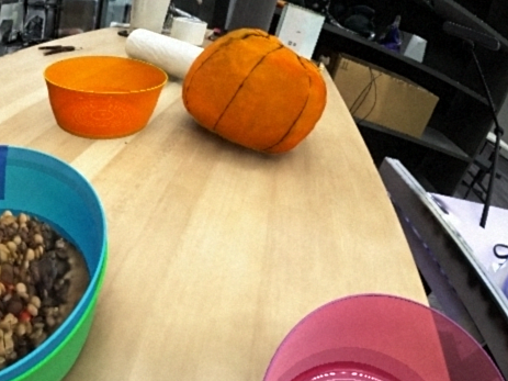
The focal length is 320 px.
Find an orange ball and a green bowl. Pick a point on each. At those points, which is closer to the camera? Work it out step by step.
Orange ball: at (223, 99), depth ≈ 25.9 cm
Green bowl: at (68, 349), depth ≈ 8.3 cm
Compare the depths: 8.3 < 25.9
Answer: green bowl
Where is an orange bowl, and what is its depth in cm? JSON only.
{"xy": [88, 110], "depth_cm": 22.7}
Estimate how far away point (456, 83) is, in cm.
140.5
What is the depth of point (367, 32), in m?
1.26
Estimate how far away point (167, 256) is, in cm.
17.6
